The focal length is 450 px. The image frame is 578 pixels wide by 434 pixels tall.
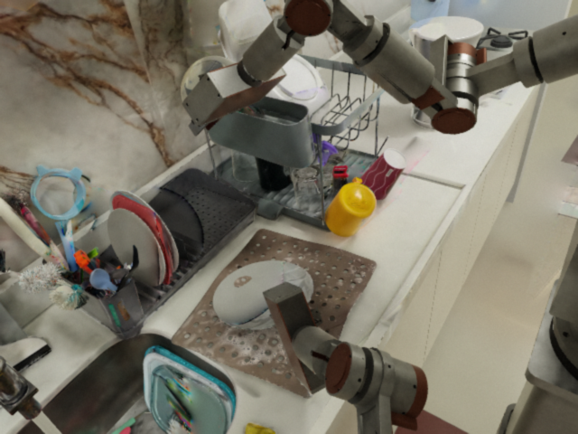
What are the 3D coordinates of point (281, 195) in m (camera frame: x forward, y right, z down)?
(1.141, -0.020, -0.054)

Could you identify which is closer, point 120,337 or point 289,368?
point 289,368

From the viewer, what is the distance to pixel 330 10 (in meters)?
0.554

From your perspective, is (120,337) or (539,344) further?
(120,337)

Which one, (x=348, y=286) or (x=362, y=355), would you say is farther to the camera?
(x=348, y=286)

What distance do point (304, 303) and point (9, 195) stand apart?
1.932 ft

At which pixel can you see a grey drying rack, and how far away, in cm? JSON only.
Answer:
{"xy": [352, 159], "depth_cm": 123.7}

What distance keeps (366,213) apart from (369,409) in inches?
19.80

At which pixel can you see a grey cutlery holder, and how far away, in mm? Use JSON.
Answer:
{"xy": [285, 146], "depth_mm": 866}

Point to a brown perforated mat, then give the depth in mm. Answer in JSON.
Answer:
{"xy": [265, 344], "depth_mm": 816}

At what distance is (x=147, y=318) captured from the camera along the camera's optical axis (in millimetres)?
888

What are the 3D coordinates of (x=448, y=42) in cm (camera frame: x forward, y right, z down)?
(77.2, 27.6, -30.3)

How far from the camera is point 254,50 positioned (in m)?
0.617

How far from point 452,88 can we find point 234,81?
35.8 cm

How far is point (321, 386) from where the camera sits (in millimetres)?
657

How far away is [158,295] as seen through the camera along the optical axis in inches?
36.46

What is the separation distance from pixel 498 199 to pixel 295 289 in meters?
1.619

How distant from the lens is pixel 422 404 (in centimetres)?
50.9

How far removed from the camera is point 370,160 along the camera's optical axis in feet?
4.019

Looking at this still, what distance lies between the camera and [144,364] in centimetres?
90.7
